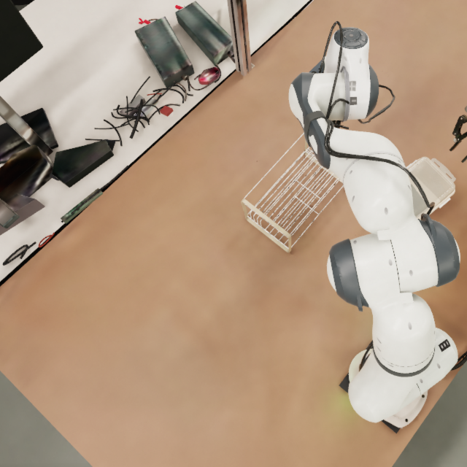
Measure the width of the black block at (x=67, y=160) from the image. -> Approximately 0.09 metres.
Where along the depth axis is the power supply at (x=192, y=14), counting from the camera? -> Approximately 1.63 metres.
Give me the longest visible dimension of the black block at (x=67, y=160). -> Approximately 0.18 metres.
